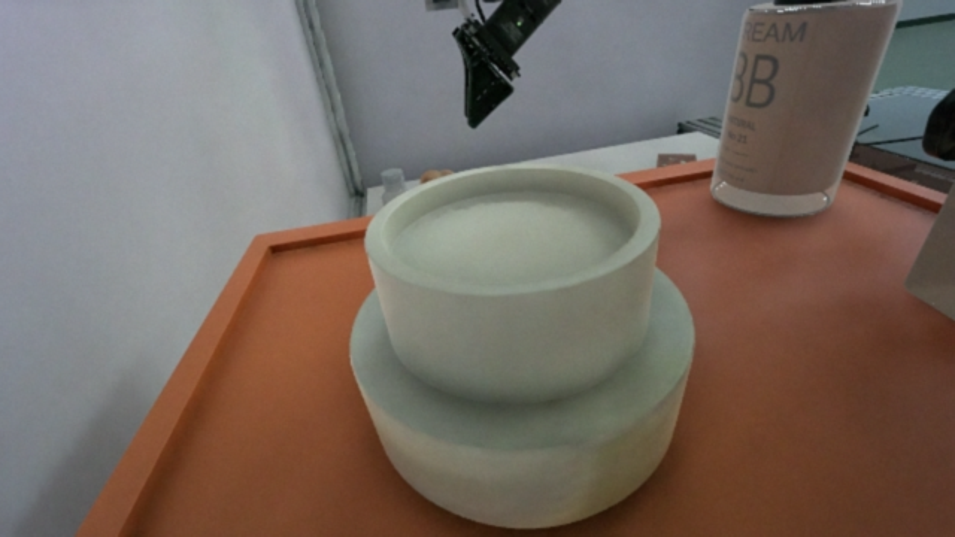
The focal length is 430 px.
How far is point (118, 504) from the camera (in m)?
0.076
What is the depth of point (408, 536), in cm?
7.0
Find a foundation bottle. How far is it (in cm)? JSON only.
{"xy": [769, 142], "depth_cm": 13.2}
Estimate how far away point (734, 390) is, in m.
0.087
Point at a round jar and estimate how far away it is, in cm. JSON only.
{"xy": [548, 305], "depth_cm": 5.1}
